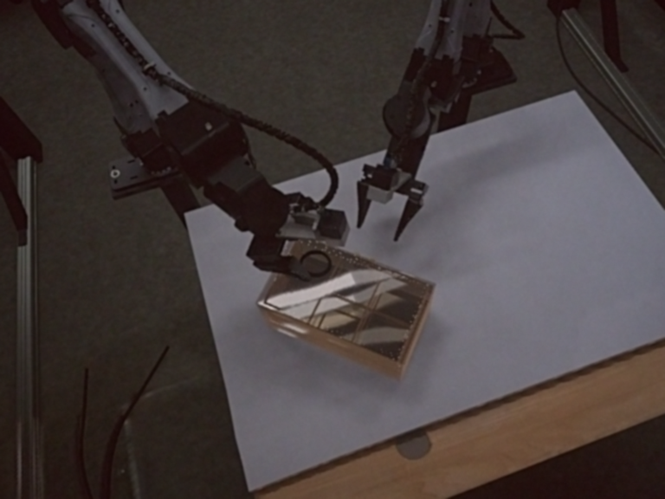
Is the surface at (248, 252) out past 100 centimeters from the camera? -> no
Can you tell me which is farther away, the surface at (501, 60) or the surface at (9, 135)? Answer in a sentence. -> Ranking the surface at (501, 60) and the surface at (9, 135) by depth, the farther comes out as the surface at (9, 135).
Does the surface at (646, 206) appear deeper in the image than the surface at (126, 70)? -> yes
